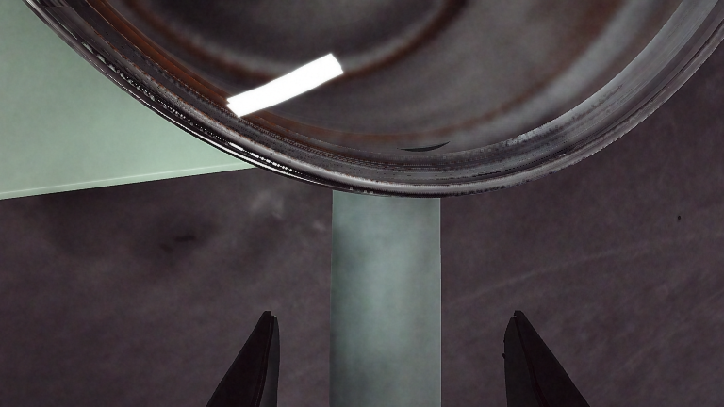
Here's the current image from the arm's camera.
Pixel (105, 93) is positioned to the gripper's left.
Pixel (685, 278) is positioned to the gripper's right.
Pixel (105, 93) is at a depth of 6 inches.
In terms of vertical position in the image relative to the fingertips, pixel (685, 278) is further up.
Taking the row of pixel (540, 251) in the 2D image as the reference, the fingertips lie below it.
